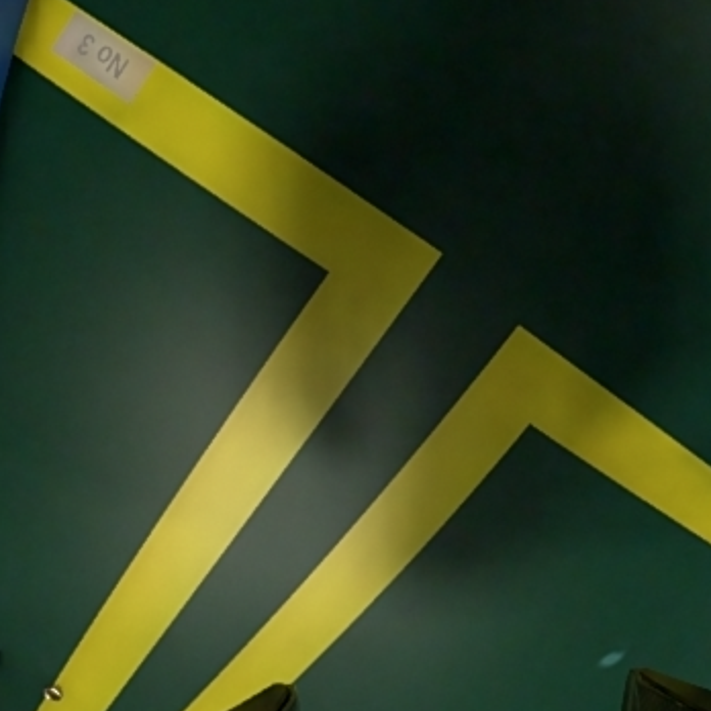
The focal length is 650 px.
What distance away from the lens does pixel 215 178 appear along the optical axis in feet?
0.52

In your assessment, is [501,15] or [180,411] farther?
[180,411]

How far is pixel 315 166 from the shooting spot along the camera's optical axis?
0.16 meters

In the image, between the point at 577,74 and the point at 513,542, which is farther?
the point at 513,542

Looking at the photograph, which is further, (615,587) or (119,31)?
(615,587)

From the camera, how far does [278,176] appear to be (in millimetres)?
158

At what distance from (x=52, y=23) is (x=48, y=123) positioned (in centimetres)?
2.8

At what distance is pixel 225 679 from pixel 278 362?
0.376 ft

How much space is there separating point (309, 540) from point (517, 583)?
6.5 cm

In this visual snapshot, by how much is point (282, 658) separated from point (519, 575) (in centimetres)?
8.1

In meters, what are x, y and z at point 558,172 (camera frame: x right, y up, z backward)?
(0.053, 0.047, -0.157)

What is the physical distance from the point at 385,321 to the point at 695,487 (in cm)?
11.2

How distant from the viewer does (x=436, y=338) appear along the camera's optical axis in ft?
0.55

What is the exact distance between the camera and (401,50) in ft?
0.49

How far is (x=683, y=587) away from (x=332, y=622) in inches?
4.59

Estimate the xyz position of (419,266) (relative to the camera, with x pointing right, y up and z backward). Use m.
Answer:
(0.016, 0.023, -0.164)

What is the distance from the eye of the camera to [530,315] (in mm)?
167

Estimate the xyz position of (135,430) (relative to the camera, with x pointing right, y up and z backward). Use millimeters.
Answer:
(-62, -22, -176)

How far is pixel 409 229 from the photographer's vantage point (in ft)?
0.53

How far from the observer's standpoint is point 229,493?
0.592 ft

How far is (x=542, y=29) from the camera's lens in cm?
14.8
